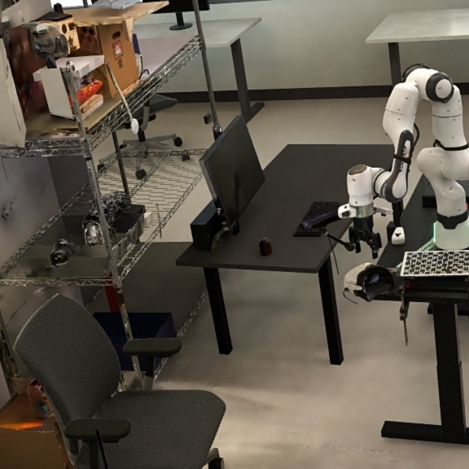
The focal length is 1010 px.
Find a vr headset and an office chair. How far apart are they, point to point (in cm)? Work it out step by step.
Vr headset: at (361, 283), depth: about 371.7 cm
Office chair: at (71, 365), depth: about 364.8 cm
Gap in the image plane: about 109.2 cm
Depth gap = 371.7 - 364.8 = 6.9 cm
Straight-line distance = sqrt(gap in the image plane^2 + depth gap^2) = sqrt(109.2^2 + 6.9^2) = 109.4 cm
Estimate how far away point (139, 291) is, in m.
5.361
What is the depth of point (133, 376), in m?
4.595
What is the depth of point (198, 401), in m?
3.848
